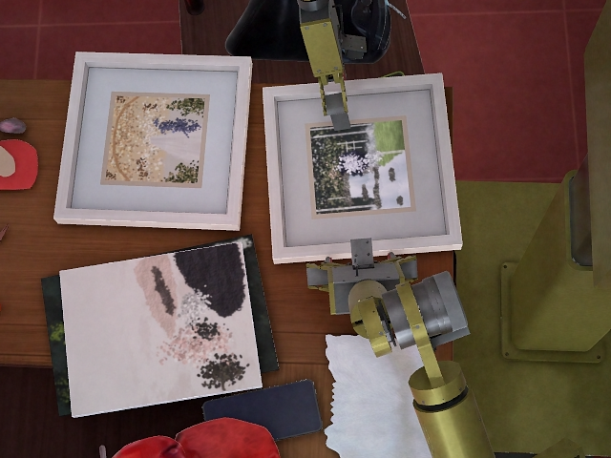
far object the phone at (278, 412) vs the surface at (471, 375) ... surface at (471, 375)
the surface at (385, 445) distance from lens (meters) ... 1.39
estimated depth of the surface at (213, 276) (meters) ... 1.47
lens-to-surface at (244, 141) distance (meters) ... 1.53
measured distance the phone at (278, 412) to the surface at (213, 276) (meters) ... 0.21
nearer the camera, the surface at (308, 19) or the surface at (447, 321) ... surface at (447, 321)
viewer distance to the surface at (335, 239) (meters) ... 1.49
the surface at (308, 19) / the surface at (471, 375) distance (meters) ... 0.81
